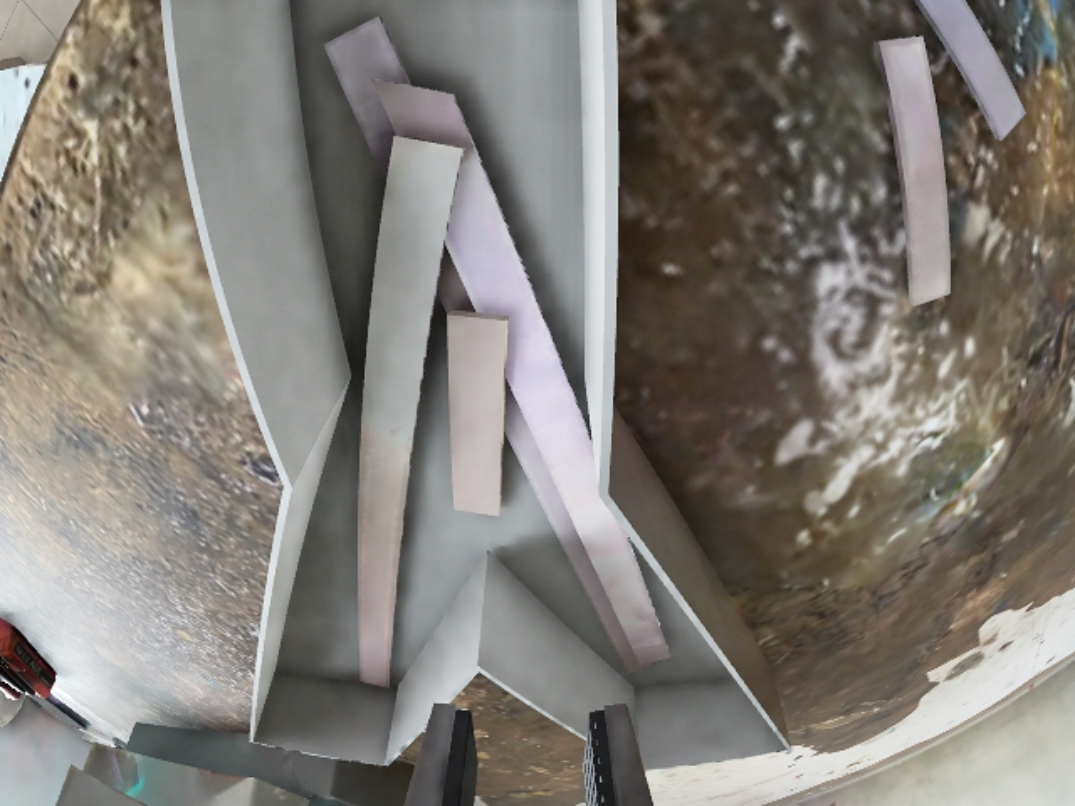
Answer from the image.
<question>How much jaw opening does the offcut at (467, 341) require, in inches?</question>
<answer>0.6in.</answer>
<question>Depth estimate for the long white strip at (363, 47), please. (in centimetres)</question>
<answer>9.9cm.</answer>
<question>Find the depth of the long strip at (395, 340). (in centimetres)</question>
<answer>13.6cm.</answer>
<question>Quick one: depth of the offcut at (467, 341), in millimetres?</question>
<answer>136mm.</answer>
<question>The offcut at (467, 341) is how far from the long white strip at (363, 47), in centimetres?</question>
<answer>7.8cm.</answer>
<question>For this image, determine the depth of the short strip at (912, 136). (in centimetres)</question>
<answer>10.7cm.</answer>
